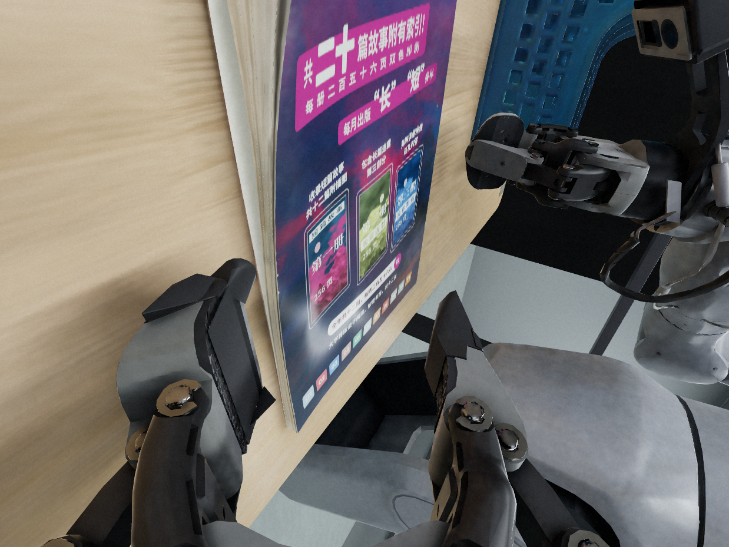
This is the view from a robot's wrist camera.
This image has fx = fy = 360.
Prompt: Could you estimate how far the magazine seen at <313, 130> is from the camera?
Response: 14.1 centimeters.

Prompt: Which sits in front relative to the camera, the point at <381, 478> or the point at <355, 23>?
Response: The point at <355, 23>.

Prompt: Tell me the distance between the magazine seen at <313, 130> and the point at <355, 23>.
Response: 4.9 centimeters.

